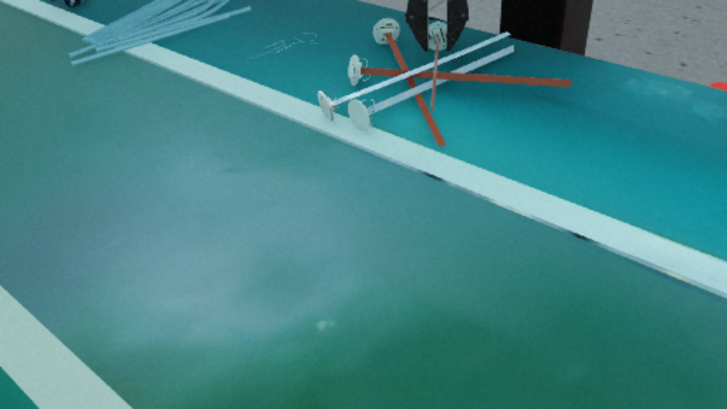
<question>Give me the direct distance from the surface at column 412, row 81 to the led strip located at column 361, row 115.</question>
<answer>approximately 0.4 ft</answer>
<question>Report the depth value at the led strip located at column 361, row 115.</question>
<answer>approximately 2.5 ft</answer>
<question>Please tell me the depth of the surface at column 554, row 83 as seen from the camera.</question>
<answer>approximately 2.5 ft</answer>
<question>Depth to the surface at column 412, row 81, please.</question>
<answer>approximately 2.7 ft</answer>
